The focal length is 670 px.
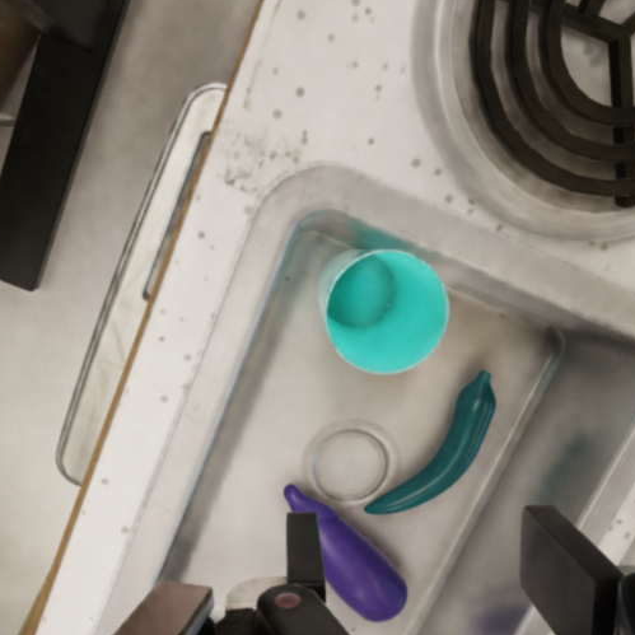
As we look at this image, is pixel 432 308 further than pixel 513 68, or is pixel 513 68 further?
pixel 432 308

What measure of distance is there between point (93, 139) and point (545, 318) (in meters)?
0.603

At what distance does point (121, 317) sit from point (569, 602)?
295mm

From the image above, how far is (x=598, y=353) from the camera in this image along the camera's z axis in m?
0.311

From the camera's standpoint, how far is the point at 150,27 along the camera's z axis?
0.751 metres

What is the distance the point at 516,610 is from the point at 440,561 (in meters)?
0.065

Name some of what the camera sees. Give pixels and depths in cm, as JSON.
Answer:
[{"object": "dark teal curved toy", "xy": [454, 451], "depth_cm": 32.8}, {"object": "turquoise cup", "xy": [401, 303], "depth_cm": 31.3}, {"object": "purple eggplant", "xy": [359, 591], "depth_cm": 32.1}]

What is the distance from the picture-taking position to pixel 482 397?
323 millimetres

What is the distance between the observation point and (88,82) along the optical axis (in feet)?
2.341

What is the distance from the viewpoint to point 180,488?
259mm

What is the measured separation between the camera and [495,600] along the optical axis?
0.311 m

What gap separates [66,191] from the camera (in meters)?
0.740

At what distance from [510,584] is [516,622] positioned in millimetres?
18

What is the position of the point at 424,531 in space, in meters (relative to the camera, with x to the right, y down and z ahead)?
(0.057, 0.114, 0.352)

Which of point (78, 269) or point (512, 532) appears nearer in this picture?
point (512, 532)

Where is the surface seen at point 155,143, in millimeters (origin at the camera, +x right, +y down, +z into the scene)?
(-182, -194, 772)

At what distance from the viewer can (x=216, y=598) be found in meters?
0.345

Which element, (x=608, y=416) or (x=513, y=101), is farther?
(x=608, y=416)
